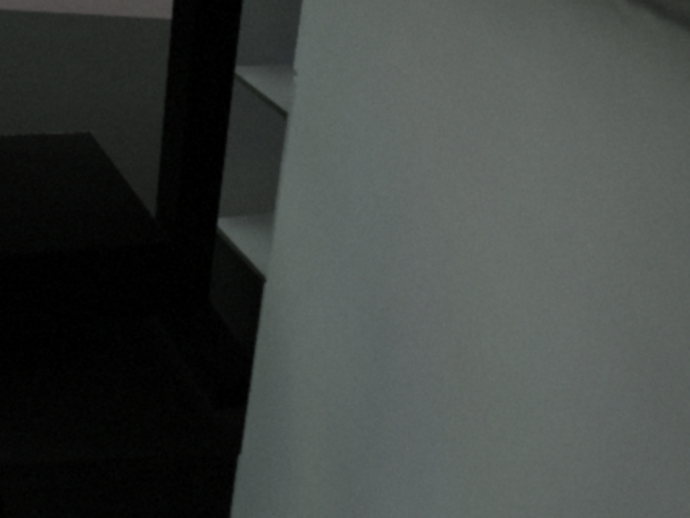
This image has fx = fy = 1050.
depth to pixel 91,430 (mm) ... 1379
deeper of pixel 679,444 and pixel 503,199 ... pixel 503,199
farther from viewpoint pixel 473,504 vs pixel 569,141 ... pixel 473,504
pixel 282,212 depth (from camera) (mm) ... 628
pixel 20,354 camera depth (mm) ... 1506
